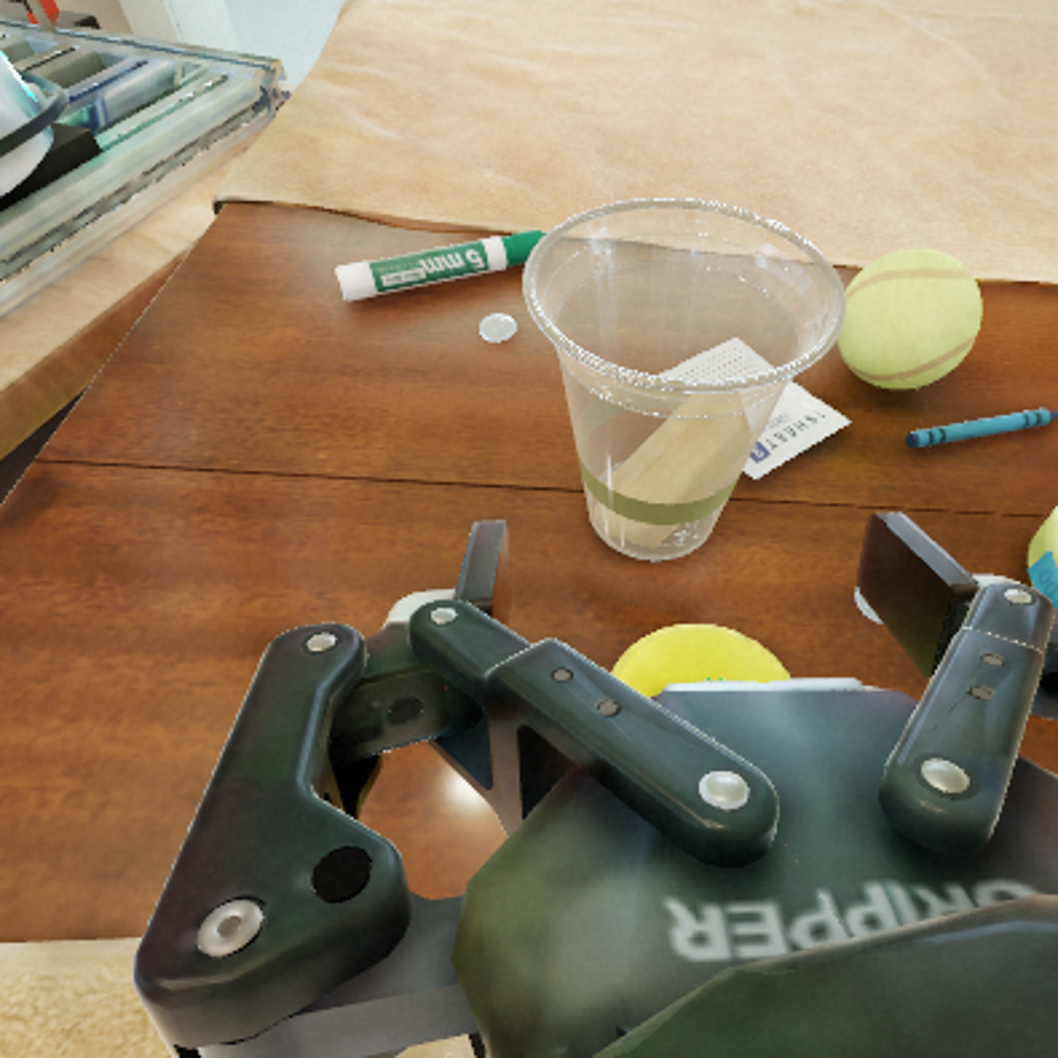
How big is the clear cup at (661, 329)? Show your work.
Actual size ≈ 9.9 cm
Endpoints: (578, 457), (740, 209)
Size in the image = √((740 - 578)² + (457 - 209)²) = 296 px
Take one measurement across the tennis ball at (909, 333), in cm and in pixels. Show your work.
Actual size ≈ 6.1 cm
Endpoints: (909, 249), (909, 388)
Size in the image = 388 - 249 = 139 px
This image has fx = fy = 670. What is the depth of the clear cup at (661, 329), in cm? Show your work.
Depth = focal length × actual size / size in the image = 670 × 9.9 / 296 = 22.4 cm
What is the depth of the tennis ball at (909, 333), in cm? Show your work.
Depth = focal length × actual size / size in the image = 670 × 6.1 / 139 = 29.4 cm
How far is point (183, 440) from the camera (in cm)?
30.3
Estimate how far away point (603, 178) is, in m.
0.435
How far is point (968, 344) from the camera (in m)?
0.303
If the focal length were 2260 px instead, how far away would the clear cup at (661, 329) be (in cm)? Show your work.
Depth = focal length × actual size / size in the image = 2260 × 9.9 / 296 = 75.6 cm
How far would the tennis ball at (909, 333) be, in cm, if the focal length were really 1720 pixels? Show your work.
Depth = focal length × actual size / size in the image = 1720 × 6.1 / 139 = 75.5 cm
